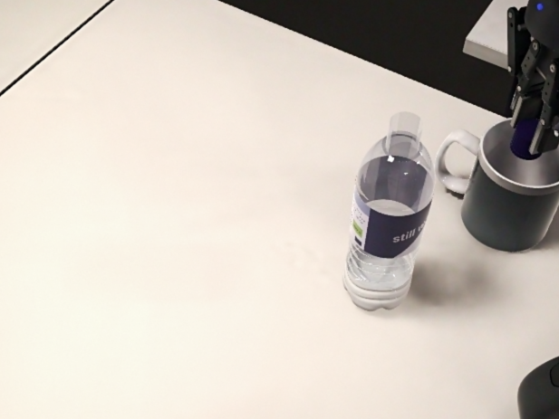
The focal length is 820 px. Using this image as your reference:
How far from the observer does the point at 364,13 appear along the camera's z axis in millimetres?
2171

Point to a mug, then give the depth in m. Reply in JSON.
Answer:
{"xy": [524, 198], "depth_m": 0.737}

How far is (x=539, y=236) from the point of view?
795 millimetres

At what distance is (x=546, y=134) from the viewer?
0.70 meters

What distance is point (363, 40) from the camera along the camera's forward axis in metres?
2.10

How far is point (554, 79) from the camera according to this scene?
25.51 inches

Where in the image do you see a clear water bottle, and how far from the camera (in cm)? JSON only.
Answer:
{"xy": [391, 202], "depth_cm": 62.4}

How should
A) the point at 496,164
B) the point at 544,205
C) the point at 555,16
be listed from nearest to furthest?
the point at 555,16 → the point at 544,205 → the point at 496,164

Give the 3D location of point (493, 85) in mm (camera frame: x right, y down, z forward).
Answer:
(523, -304, 2006)

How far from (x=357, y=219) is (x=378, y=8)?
5.326ft

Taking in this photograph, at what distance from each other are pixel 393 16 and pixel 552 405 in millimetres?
1778

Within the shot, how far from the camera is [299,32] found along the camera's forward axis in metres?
2.12

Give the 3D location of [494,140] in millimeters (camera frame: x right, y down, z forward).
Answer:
(207, -66, 790)

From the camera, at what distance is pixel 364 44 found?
209.3 cm

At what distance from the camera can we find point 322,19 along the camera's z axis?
215.3 cm

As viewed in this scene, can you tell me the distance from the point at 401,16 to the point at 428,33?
0.295ft

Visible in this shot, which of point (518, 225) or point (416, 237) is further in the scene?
point (518, 225)

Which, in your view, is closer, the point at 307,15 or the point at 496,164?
the point at 496,164

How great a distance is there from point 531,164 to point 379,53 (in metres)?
1.31
